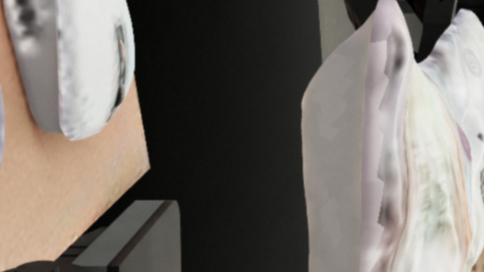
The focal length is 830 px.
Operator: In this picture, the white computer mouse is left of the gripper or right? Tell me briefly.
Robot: With respect to the fingers, the white computer mouse is located on the left.
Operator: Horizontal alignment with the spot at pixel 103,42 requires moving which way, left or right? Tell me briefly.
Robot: Relative to my fingers, the spot at pixel 103,42 is on my left.
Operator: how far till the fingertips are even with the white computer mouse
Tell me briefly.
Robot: The approach-axis offset between the TCP and the white computer mouse is 209 millimeters.
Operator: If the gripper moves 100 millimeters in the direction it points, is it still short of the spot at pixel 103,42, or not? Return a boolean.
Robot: true
